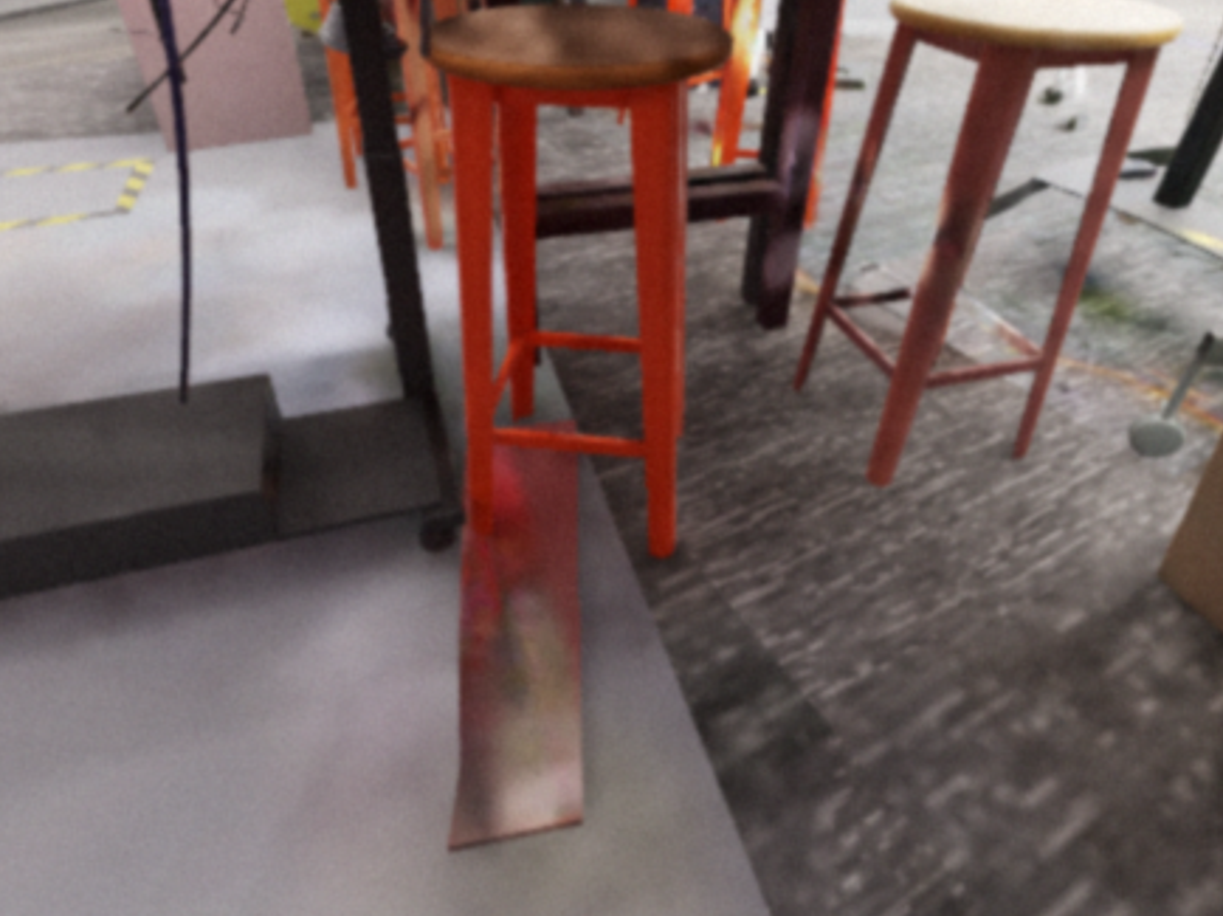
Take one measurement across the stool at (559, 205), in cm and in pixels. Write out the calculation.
Actual span ≈ 54.5 cm
Edges: (532, 447), (583, 3)
Span in the image = √((583 − 532)² + (447 − 3)²) = 447 px
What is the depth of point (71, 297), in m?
1.624
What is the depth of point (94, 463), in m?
0.906
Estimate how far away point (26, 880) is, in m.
0.716
